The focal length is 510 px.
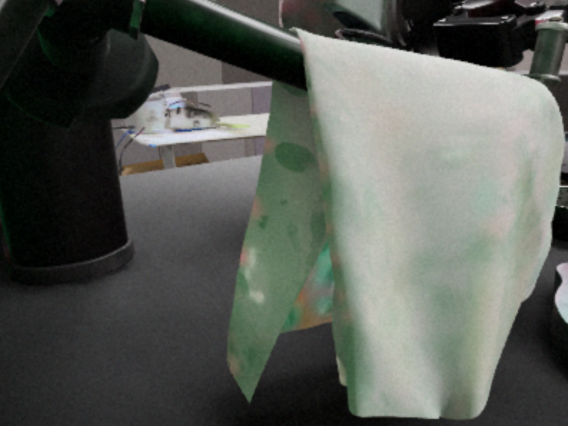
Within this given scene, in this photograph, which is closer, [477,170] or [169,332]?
[477,170]

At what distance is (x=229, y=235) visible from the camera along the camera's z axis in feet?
1.780

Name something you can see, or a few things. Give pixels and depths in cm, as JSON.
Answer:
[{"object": "round black container", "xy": [565, 226], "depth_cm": 47.7}, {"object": "towel", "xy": [421, 233], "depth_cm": 20.7}]

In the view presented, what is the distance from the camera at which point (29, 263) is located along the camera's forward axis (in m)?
0.433

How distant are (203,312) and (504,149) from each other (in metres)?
0.250

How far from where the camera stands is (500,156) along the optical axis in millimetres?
206

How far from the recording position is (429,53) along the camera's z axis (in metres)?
0.405

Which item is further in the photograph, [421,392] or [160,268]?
[160,268]

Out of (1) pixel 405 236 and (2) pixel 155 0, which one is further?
(1) pixel 405 236

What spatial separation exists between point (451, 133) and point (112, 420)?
222 mm

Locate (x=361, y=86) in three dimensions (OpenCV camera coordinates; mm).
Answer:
(31, -50, 203)

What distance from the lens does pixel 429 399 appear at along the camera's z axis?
210 millimetres

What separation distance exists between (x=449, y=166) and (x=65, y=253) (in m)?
0.344

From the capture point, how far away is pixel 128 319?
375 millimetres

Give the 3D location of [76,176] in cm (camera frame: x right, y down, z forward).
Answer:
(-17.1, -3.0, 42.3)

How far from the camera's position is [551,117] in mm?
220

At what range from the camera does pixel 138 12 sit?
0.605ft

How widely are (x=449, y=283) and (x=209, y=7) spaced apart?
0.471ft
